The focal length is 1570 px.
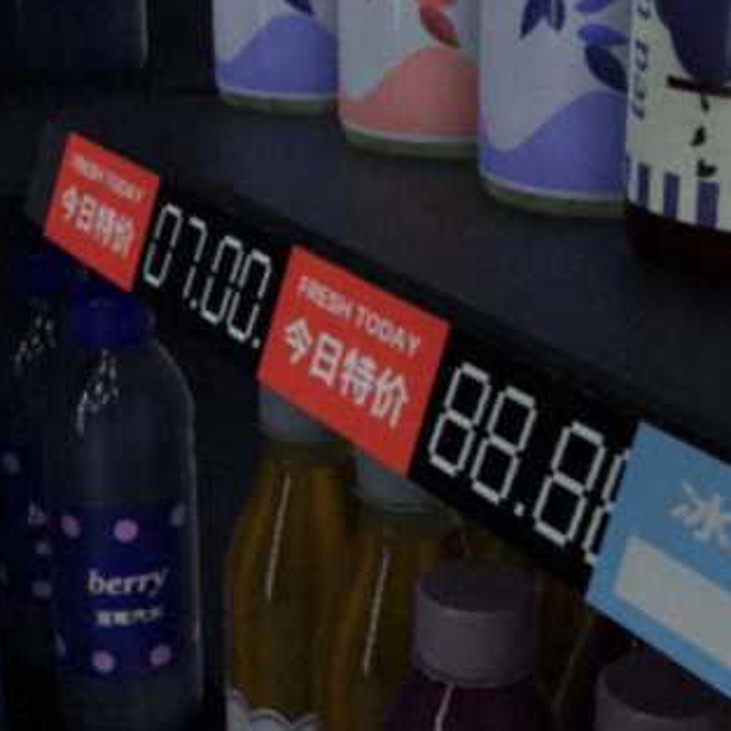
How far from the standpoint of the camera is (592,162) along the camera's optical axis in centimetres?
36.7

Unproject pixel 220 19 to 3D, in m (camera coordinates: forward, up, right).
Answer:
(0.484, 0.107, -0.045)

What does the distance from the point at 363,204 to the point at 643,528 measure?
152 mm

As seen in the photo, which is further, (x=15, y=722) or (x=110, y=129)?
(x=15, y=722)

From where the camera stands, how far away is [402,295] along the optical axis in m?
0.331

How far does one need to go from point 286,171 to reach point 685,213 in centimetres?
12.6

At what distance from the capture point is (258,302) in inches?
14.35

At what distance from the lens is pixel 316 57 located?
0.472 metres

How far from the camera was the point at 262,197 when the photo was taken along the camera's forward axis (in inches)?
15.32

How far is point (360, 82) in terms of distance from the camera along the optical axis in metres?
0.430

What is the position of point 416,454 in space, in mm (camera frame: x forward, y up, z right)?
(310, -17, 10)

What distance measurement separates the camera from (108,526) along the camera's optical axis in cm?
68.1

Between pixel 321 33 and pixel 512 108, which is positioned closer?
pixel 512 108

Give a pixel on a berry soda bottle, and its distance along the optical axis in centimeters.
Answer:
[122, 683], 70.9 centimeters

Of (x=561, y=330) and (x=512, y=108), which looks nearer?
(x=561, y=330)

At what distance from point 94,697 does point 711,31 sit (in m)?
0.496

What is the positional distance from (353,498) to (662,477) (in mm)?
283

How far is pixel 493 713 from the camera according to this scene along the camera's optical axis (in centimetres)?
40.7
